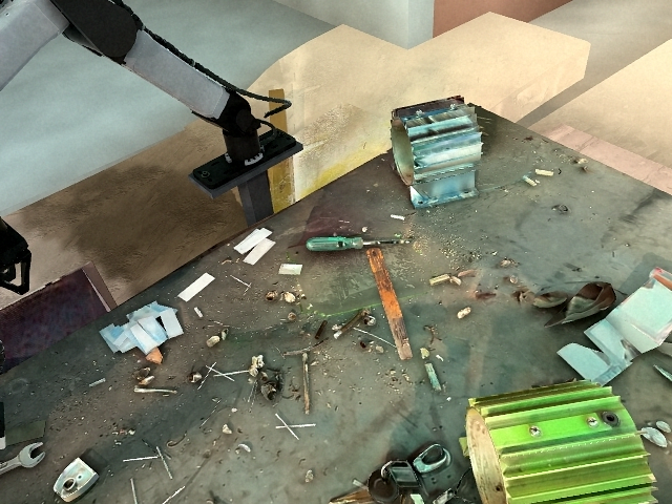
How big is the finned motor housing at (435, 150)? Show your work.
True size ≈ 16.4 cm
Edge pixels: (425, 102), (446, 201)
Size in the image = √((446 - 425)² + (201 - 102)²) = 101 px
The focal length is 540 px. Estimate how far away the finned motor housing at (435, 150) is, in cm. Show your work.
Distance from the camera = focal length · true size / size in the image = 540 · 16.4 / 101 = 87.7 cm
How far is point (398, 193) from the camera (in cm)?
92.3
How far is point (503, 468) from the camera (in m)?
0.451
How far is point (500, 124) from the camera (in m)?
1.050
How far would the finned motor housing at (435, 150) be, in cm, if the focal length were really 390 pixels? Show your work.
Distance from the camera = focal length · true size / size in the image = 390 · 16.4 / 101 = 63.3 cm
